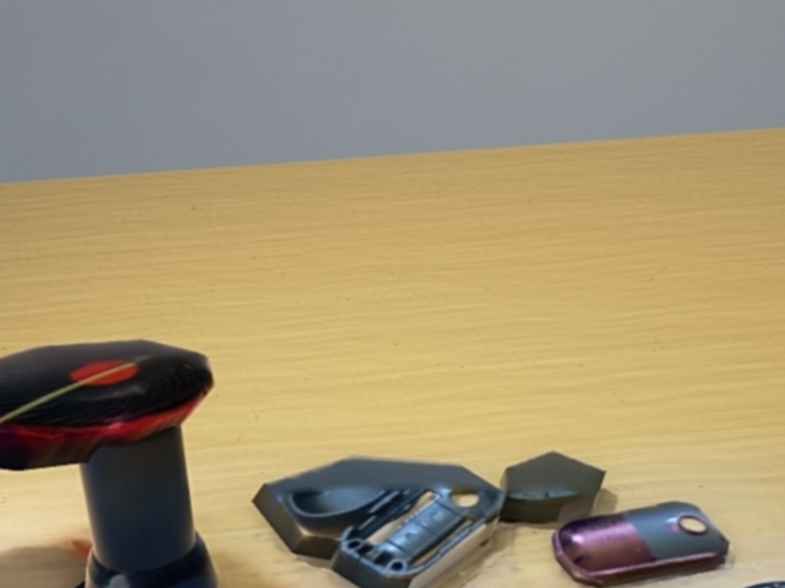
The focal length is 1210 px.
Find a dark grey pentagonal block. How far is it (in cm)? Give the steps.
Pixel: (565, 497)
Edge pixels: (500, 480), (598, 491)
Size in pixels = sqrt((598 - 500)^2 + (491 - 480)^2) = 99 px
Actual size: about 3.9 cm
Distance from the camera = focal length * actual size / size in pixels = 1210 * 3.9 / 99 = 47.7 cm
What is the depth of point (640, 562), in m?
0.450
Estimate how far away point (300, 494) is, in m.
0.481
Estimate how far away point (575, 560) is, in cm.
45.4
